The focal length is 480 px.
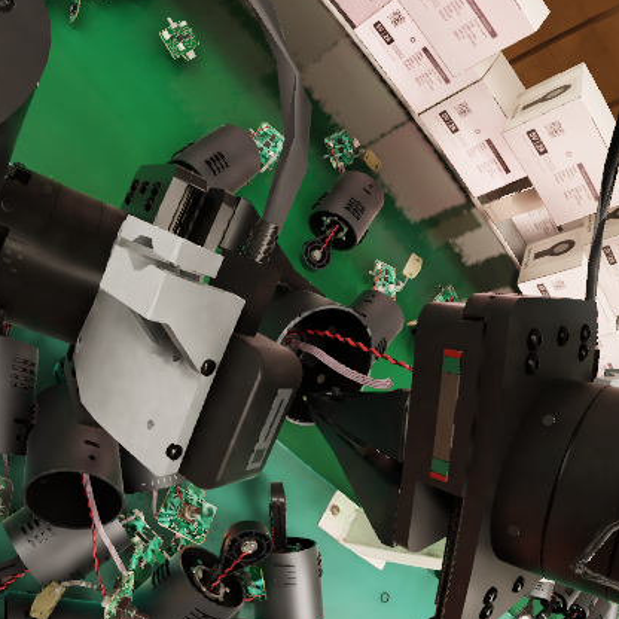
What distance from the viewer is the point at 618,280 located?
64.8cm

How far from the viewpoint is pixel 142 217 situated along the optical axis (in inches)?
6.70

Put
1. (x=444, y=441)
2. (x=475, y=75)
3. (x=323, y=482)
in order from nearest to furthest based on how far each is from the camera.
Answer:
(x=444, y=441) < (x=323, y=482) < (x=475, y=75)

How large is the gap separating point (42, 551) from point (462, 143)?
678mm

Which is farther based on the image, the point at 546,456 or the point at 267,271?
the point at 267,271

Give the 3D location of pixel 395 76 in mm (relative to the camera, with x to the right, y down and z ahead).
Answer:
(118, -331, 619)

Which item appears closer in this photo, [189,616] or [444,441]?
[444,441]

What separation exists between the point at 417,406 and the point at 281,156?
0.077 meters

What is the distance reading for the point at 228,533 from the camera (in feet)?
0.876

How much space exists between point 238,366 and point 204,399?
0.041 feet

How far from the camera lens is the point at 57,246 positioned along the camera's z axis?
14.5cm

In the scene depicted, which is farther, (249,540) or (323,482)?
(323,482)

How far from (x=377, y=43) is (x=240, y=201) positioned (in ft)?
1.809

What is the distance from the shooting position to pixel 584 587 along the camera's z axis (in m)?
0.089

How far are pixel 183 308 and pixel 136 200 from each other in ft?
0.357

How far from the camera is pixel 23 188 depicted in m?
0.140

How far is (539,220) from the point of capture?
735mm

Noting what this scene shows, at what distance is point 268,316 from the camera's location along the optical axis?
0.202m

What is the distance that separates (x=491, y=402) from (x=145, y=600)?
0.268 metres

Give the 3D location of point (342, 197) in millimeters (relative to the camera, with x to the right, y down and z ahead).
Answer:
(32, -108, 451)

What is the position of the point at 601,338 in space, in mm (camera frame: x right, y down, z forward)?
(510, 57, 732)

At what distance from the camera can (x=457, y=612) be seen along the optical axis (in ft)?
0.349

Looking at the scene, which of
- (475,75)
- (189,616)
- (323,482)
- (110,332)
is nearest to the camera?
(110,332)
